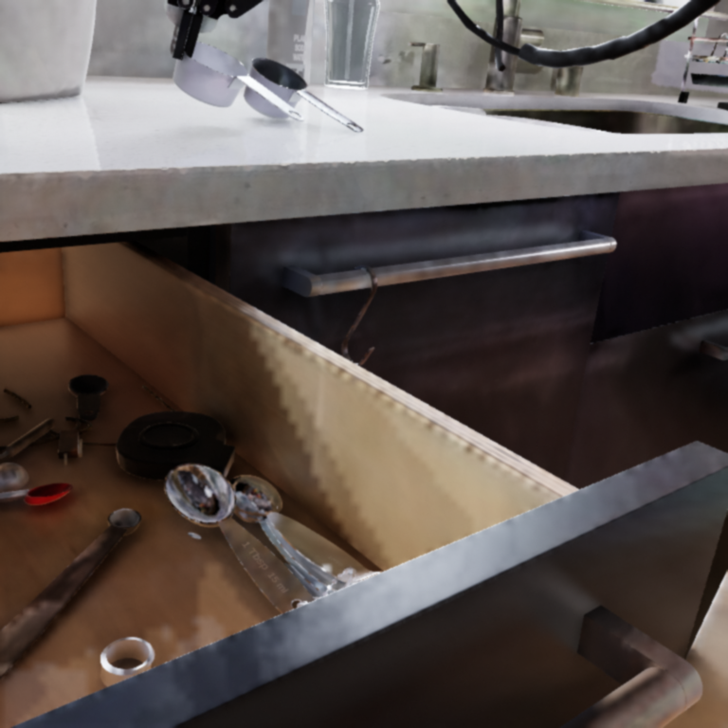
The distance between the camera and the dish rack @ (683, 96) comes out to 1.56 m.
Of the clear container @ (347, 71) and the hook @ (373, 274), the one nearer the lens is the hook.
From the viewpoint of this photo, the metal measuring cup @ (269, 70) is 0.76 m away.
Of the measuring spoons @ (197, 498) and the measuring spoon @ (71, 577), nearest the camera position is the measuring spoon.
